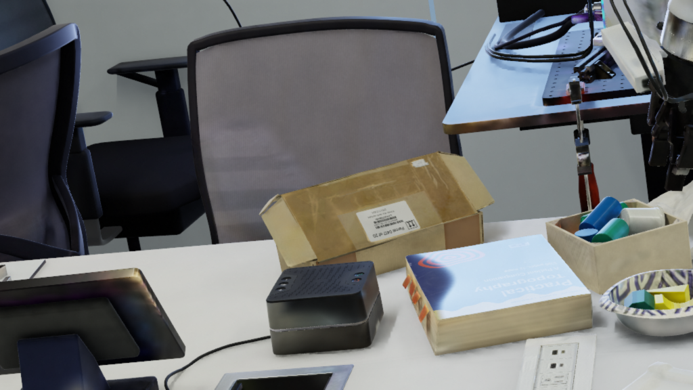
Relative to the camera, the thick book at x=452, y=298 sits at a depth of one hundred ninety-one centimetres.
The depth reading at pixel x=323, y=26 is two hundred sixty-two centimetres.
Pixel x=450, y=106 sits two hundred fifty-three centimetres from the camera.
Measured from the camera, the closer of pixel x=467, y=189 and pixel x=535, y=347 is pixel x=535, y=347.
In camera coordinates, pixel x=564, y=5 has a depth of two hundred ninety-two centimetres.
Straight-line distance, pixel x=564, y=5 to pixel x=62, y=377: one hundred forty-four centimetres.
